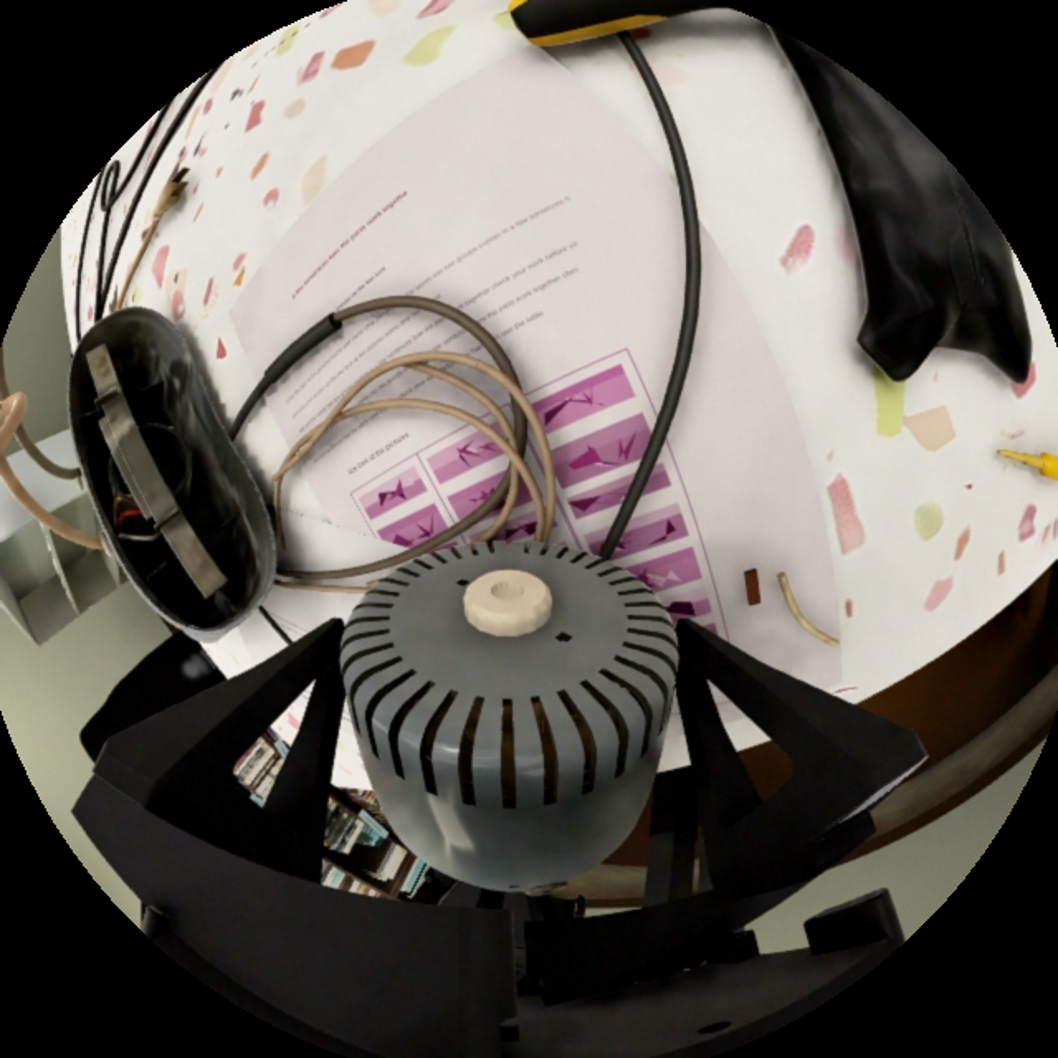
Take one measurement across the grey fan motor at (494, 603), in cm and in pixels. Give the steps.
Actual size ≈ 2.0 cm
Opposite edges: (464, 603), (551, 603)
Size in the image = 551 − 464 = 87 px
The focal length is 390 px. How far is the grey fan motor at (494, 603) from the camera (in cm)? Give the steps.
Distance from the camera = focal length × actual size / size in the image = 390 × 2.0 / 87 = 9.0 cm
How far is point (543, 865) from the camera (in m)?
0.071
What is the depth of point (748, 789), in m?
0.075
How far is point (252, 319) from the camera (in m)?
0.132
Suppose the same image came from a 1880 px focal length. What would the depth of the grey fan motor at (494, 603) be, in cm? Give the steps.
Distance from the camera = focal length × actual size / size in the image = 1880 × 2.0 / 87 = 43.2 cm
